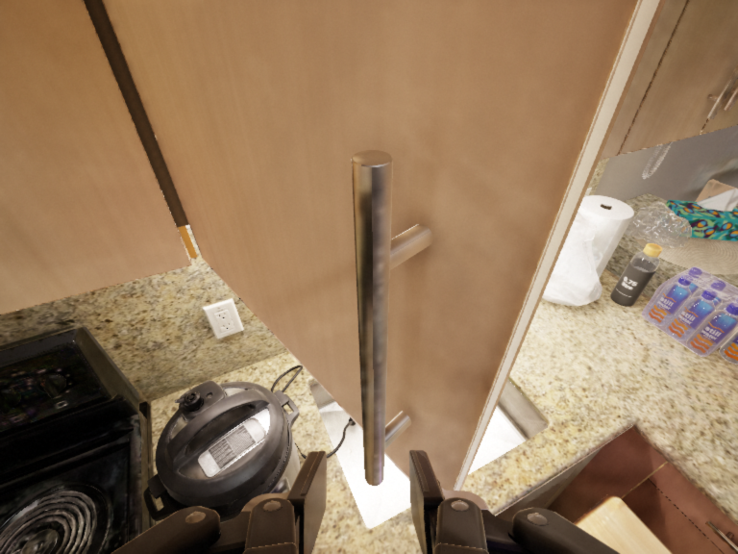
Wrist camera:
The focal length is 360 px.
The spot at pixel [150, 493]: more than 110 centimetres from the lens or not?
No
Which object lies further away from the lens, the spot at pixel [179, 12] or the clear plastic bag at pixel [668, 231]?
The clear plastic bag at pixel [668, 231]
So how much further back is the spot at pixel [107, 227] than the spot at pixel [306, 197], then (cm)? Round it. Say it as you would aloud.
Twenty centimetres
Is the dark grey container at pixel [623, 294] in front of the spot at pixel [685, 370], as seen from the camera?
No
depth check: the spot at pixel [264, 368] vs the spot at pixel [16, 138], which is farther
The spot at pixel [264, 368]
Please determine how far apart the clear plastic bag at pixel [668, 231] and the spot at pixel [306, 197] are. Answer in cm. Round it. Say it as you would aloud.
One hundred forty-seven centimetres
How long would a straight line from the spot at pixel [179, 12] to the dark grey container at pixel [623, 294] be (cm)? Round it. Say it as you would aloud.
One hundred thirty-nine centimetres
